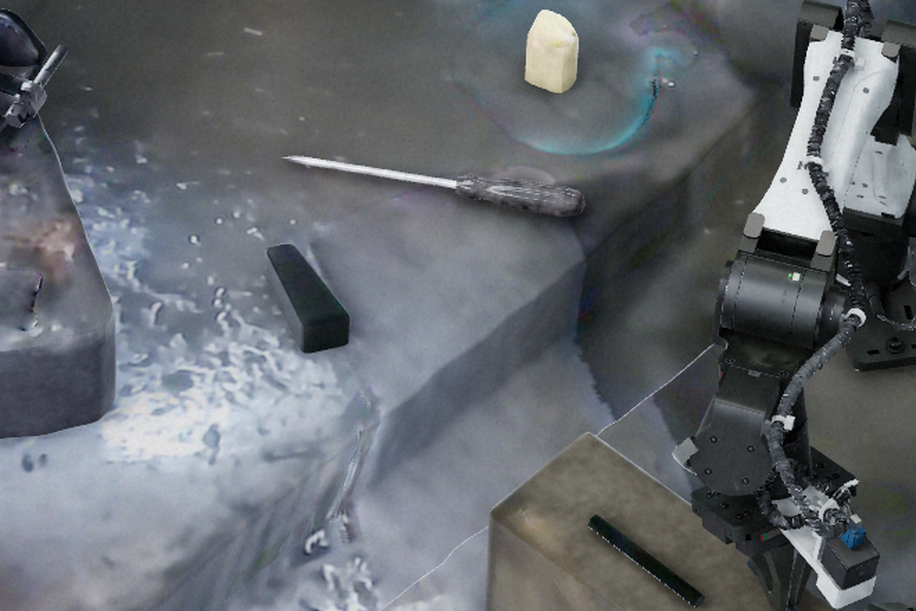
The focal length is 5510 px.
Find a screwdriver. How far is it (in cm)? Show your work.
Location: (516, 189)
Endpoints: (281, 157), (585, 205)
Span in pixels = √((585 - 281)² + (205 - 157)²) = 308 px
Physical span ≈ 24.4 cm
Distance from the camera = focal length × physical span / span in pixels = 5510 × 24.4 / 308 = 436.5 cm
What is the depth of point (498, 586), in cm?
403.1
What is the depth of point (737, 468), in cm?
374.3
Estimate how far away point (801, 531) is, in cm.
381.8
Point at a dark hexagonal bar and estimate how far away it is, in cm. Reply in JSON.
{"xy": [691, 597], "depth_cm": 392.7}
